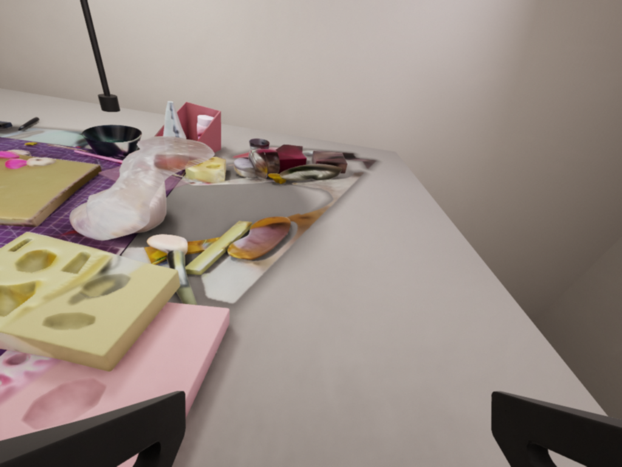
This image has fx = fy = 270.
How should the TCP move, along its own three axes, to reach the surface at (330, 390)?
6mm to the right, 60mm down, 111mm forward

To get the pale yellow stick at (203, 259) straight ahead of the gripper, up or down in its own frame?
Up

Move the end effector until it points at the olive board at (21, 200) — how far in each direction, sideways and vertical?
327mm to the left, 91mm up

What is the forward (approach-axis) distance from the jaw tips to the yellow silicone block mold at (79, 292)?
100mm

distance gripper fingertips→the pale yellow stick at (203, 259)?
227mm

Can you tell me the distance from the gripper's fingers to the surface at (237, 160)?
439mm

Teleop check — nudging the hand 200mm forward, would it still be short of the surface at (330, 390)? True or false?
False

